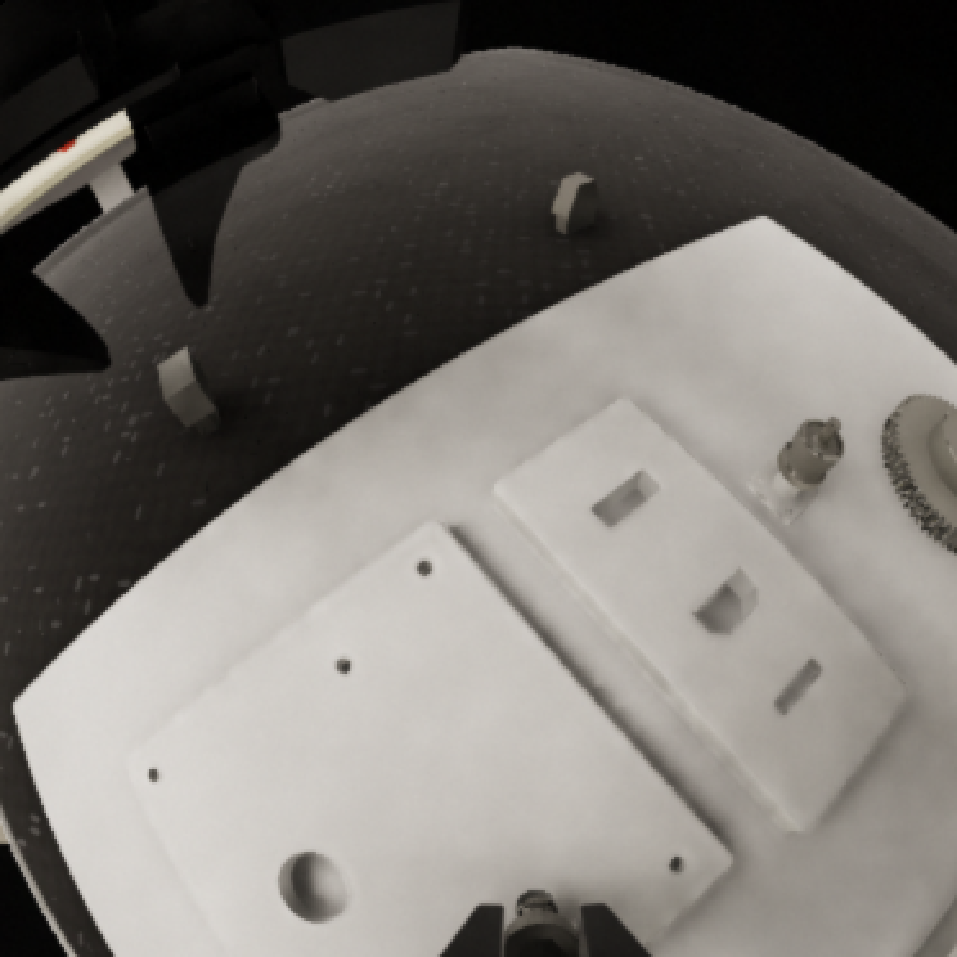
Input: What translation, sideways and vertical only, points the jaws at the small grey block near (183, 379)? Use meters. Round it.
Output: left 0.11; up 0.11
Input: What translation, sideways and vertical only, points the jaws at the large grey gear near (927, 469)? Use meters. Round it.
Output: right 0.13; up 0.08
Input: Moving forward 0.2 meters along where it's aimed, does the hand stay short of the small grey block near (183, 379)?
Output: no
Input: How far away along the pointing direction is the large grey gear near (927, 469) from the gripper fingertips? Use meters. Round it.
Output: 0.08
